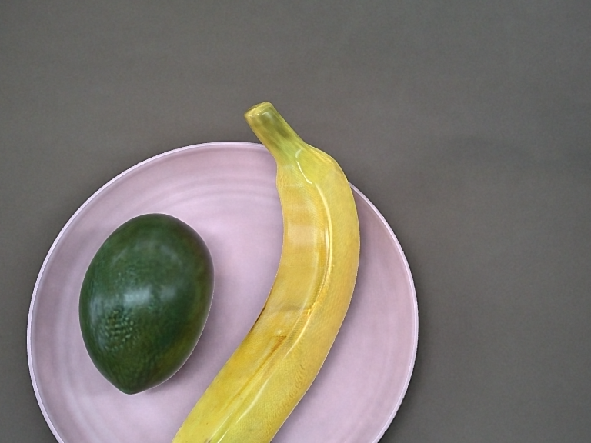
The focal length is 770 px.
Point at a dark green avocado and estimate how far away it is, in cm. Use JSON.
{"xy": [154, 337], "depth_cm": 35.6}
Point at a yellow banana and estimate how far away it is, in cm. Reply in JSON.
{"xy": [322, 248], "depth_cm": 38.5}
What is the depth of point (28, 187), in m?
0.452
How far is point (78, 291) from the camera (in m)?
0.418
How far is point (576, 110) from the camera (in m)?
0.464
